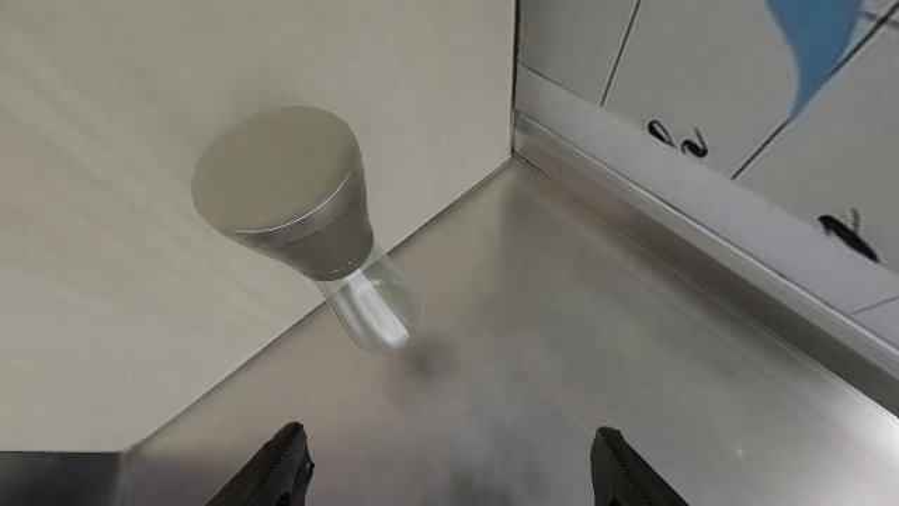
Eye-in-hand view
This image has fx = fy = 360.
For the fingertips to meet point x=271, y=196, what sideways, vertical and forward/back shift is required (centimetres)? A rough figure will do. left: 6 centimetres; up: 4 centimetres; forward: 6 centimetres
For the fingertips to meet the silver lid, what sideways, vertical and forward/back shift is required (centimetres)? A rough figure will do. left: 5 centimetres; up: 5 centimetres; forward: 7 centimetres
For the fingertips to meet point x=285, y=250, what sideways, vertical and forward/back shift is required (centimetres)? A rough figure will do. left: 6 centimetres; up: 2 centimetres; forward: 6 centimetres
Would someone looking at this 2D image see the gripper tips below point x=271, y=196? yes
